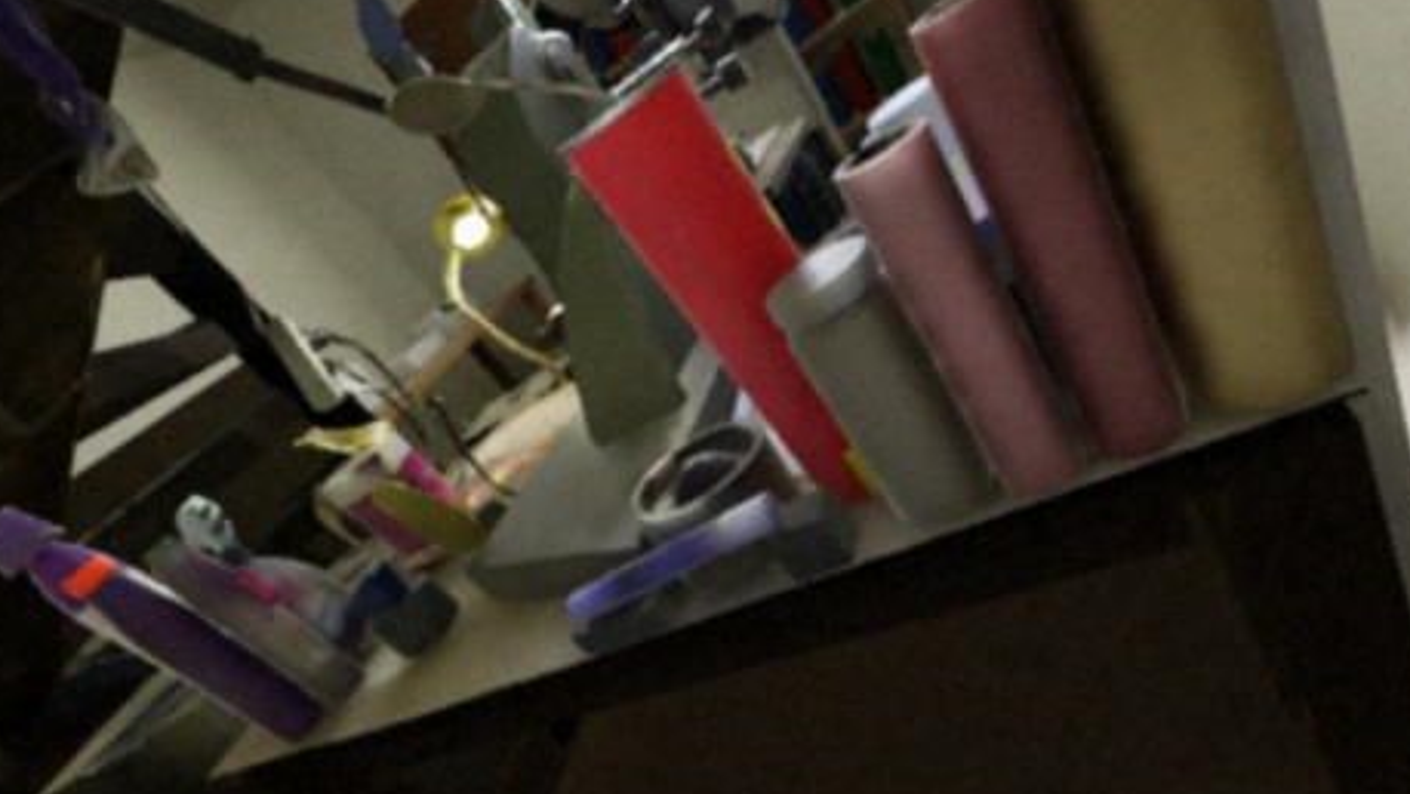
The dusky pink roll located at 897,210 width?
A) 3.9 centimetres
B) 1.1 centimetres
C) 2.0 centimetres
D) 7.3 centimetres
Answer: A
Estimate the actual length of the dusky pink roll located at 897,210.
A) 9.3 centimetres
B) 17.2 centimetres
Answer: B
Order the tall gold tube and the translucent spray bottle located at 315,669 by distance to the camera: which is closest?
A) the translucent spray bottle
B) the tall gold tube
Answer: B
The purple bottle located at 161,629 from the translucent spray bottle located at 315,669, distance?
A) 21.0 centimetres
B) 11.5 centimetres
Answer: B
